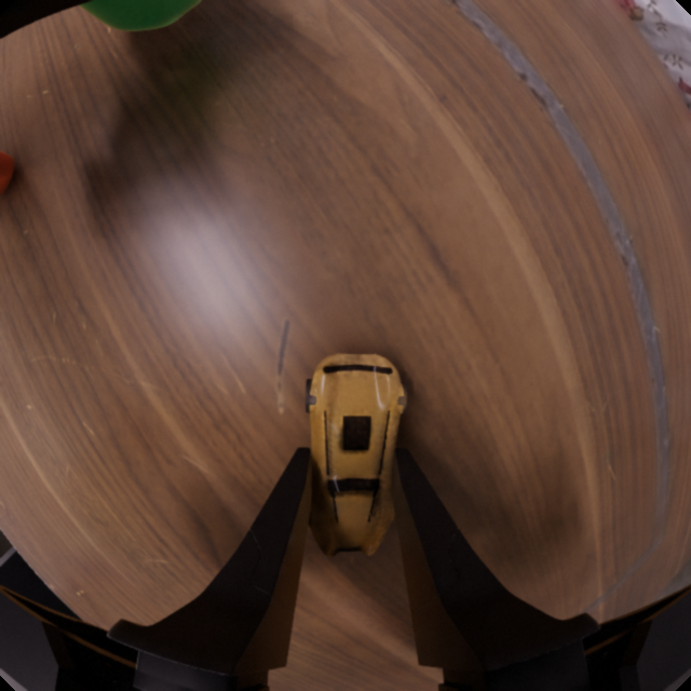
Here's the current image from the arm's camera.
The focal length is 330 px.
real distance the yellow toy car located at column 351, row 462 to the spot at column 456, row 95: 169 mm.
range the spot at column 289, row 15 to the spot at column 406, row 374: 192 mm.
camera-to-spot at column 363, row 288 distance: 130 mm.
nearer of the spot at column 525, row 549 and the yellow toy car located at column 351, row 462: The yellow toy car located at column 351, row 462.
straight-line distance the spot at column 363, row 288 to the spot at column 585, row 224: 131 mm.
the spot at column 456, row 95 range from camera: 122 mm.
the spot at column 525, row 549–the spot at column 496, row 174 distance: 217 mm.
